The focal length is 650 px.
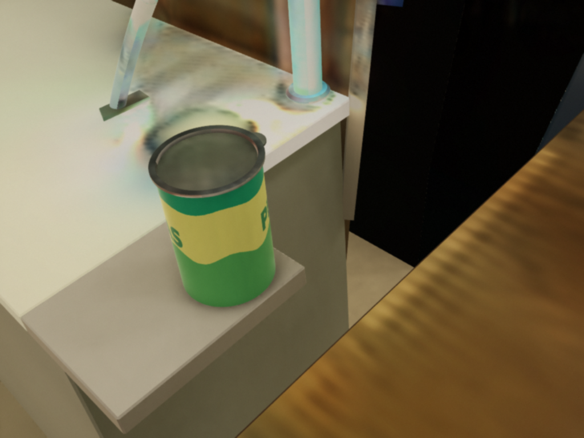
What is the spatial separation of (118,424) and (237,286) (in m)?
0.091

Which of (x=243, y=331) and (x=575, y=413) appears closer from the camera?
(x=575, y=413)

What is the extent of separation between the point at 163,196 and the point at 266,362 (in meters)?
0.331

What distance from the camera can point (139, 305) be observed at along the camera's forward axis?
14.32 inches

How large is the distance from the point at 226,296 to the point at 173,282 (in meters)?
0.041

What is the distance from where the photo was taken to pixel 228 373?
22.50 inches

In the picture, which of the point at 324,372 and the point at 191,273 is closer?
the point at 324,372

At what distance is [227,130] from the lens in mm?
341

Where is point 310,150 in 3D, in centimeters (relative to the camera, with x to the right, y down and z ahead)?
(1.5, -5.5, 52.0)

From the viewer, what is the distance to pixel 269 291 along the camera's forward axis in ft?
1.193

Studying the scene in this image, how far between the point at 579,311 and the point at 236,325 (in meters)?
0.244

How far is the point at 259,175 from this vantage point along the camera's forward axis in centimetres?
32.0

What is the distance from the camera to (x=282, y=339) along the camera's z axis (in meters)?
0.614

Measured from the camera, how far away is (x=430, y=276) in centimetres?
13.4

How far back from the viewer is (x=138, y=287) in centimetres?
37.4

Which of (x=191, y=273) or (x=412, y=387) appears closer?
(x=412, y=387)

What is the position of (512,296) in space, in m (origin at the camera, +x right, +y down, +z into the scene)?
(0.044, 0.015, 0.128)

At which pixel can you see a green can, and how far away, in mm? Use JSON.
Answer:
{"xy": [227, 177], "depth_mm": 314}
